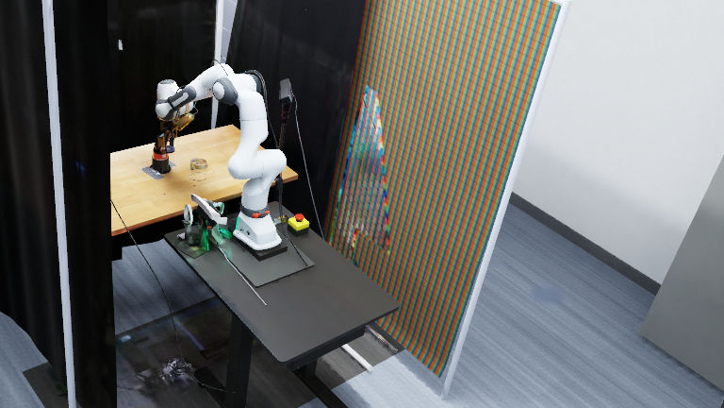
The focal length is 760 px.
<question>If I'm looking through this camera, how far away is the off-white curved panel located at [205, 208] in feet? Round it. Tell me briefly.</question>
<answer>The depth is 10 feet.</answer>
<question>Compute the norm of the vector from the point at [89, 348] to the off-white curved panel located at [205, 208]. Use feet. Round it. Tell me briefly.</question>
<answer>Straight line: 3 feet.</answer>
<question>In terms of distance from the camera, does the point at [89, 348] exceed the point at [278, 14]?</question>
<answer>no</answer>
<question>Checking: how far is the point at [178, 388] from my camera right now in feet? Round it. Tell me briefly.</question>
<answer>12 feet.</answer>
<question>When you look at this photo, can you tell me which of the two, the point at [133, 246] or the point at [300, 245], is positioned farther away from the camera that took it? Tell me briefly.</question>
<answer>Looks like the point at [133, 246].</answer>
